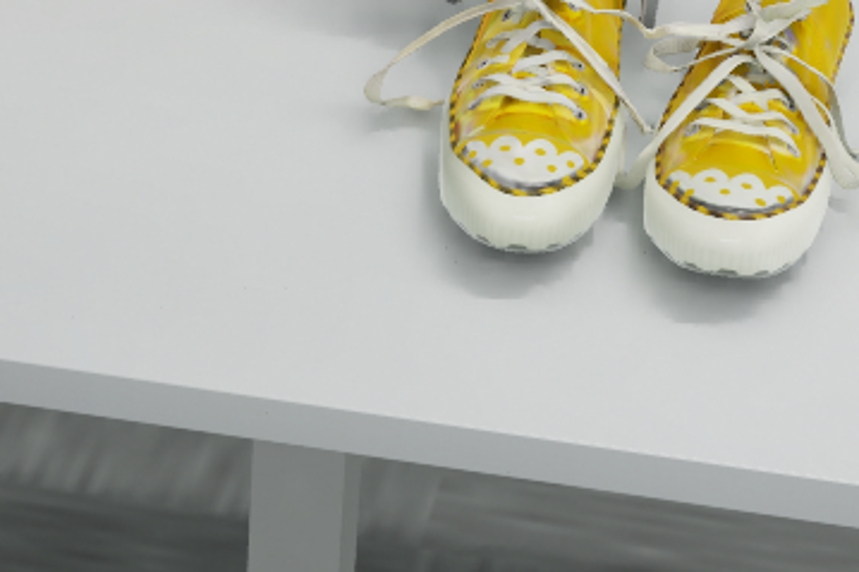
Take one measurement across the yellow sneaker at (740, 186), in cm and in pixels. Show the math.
True size ≈ 8.6 cm
Edges: (678, 124), (805, 251)
Size in pixels = √((805 - 678)² + (251 - 124)²) = 180 px
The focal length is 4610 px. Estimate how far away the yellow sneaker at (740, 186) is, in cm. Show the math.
Distance from the camera = focal length × true size / size in pixels = 4610 × 8.6 / 180 = 220.3 cm
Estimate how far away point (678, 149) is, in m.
2.109
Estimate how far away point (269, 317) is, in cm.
204.4
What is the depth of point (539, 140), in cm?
209.3
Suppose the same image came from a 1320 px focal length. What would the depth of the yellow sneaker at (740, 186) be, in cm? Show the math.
Distance from the camera = focal length × true size / size in pixels = 1320 × 8.6 / 180 = 63.1 cm
